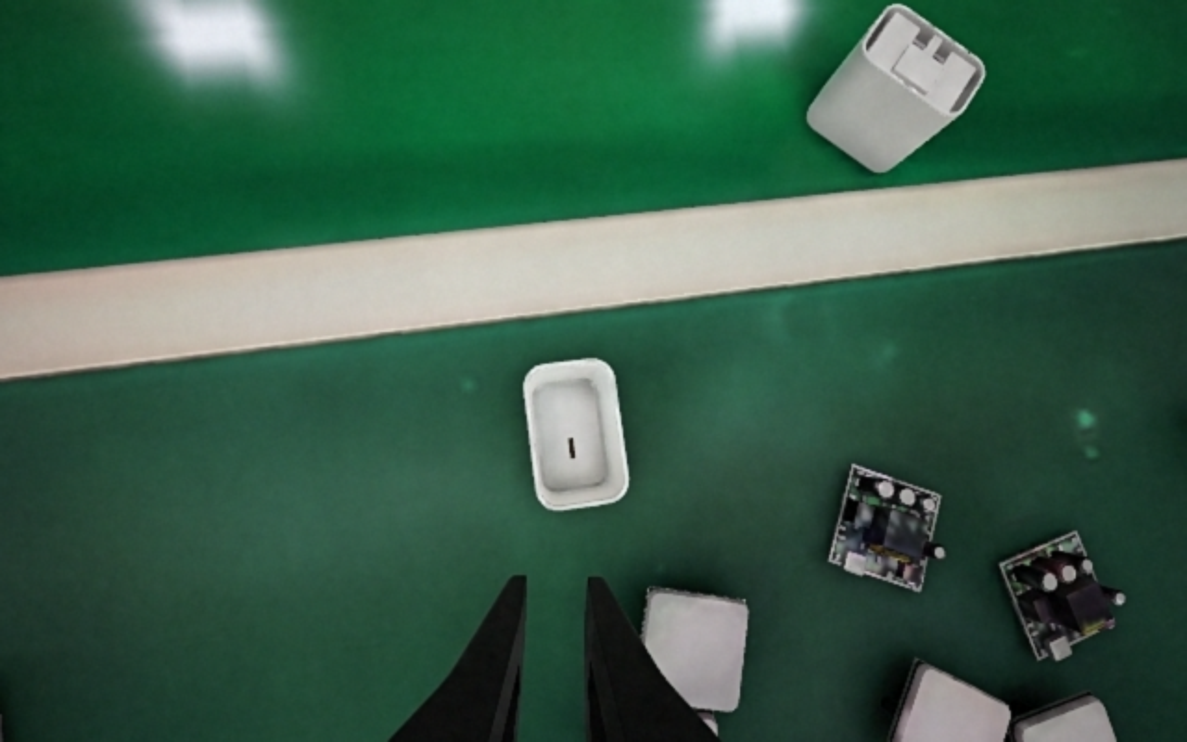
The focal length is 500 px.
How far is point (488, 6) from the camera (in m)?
0.220
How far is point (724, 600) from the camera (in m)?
0.177
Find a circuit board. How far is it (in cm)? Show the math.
Location: (881, 524)
Edges: (878, 578), (905, 482)
Size in the image = √((905 − 878)² + (578 − 482)²) = 100 px
Physical size ≈ 4.0 cm
Depth = focal length × physical size / size in the image = 500 × 4.0 / 100 = 20.0 cm
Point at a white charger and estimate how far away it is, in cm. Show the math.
Location: (885, 99)
Edges: (845, 57), (943, 127)
Size in the image = √((943 − 845)² + (127 − 57)²) = 120 px
Physical size ≈ 4.5 cm
Depth = focal length × physical size / size in the image = 500 × 4.5 / 120 = 18.8 cm
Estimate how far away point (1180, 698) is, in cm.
20.7
